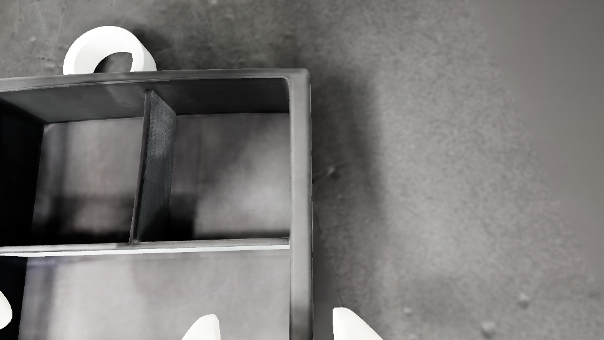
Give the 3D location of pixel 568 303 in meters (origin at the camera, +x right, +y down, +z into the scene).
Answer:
(0.134, 0.067, 0.223)

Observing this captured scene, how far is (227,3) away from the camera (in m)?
0.28

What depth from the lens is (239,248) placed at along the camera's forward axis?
223 millimetres

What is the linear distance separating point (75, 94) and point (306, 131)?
4.83 inches

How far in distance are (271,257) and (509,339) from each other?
0.13m

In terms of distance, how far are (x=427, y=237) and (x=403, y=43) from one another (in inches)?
4.46

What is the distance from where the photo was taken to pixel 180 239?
241 mm

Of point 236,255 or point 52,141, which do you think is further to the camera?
point 52,141

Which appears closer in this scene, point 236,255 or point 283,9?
point 236,255

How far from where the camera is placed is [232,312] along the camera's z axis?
0.23 m

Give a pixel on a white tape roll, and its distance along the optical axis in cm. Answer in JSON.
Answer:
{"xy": [87, 59], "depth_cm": 26.3}

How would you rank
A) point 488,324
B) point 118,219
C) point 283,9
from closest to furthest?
point 488,324 → point 118,219 → point 283,9

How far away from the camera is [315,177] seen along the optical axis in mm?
247

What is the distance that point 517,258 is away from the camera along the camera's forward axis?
0.23 meters

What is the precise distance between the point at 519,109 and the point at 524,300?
0.336 feet

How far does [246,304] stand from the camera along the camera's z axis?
0.23 meters

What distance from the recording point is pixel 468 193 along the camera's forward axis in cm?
23.8

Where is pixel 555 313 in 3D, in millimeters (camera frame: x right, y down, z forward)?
(127, 72, 222)
